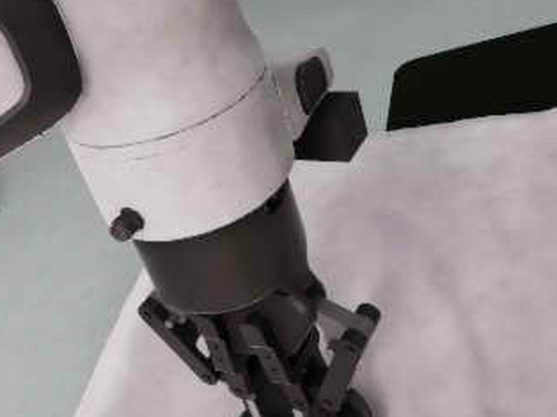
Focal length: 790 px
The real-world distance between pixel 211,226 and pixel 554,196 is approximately 33.3 cm.
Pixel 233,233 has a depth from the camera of 32.7 cm.
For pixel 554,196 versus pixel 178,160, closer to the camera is pixel 178,160.
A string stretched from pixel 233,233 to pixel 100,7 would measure 10.8 cm.
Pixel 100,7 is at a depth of 26.2 cm.
